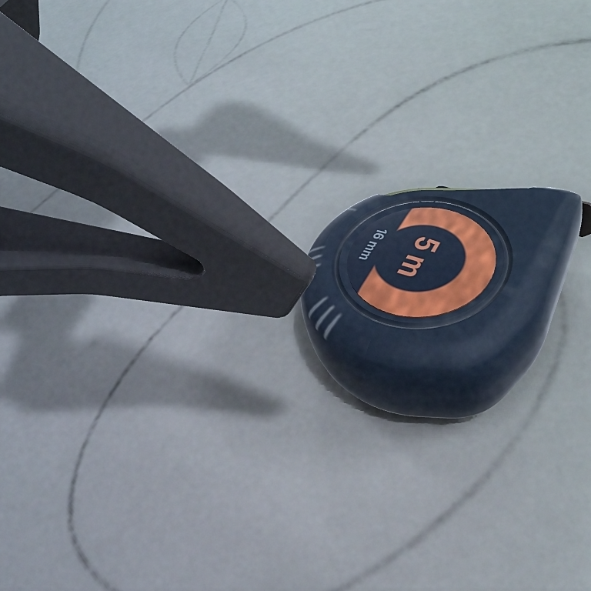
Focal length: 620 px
(1) Looking from the camera, how much further away is the spot at pixel (x=373, y=145) than the spot at pixel (x=362, y=510) (inches)?
Solution: 3.6 inches
(2) Is the spot at pixel (x=303, y=445) less than 5 inches out from the lens?
Solution: No
(3) Please report the distance between the lens and the spot at pixel (x=308, y=532). Give it in inches.
Solution: 6.2 inches
(4) Distance, the spot at pixel (x=373, y=145) to the spot at pixel (x=128, y=210) (inches)?
Solution: 7.1 inches
(5) the camera and the spot at pixel (x=128, y=210) less than 2 inches apart?
Solution: No
(6) From the spot at pixel (x=362, y=510), how far is the spot at pixel (x=411, y=519) (inches)?
Solution: 0.5 inches
